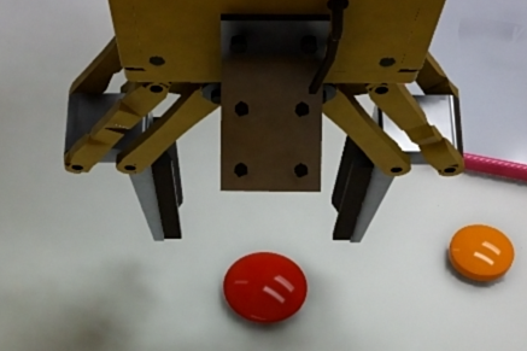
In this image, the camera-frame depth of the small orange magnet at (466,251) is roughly 415 millimetres.
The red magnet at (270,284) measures 39 millimetres across.
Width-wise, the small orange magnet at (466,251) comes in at 30 millimetres.
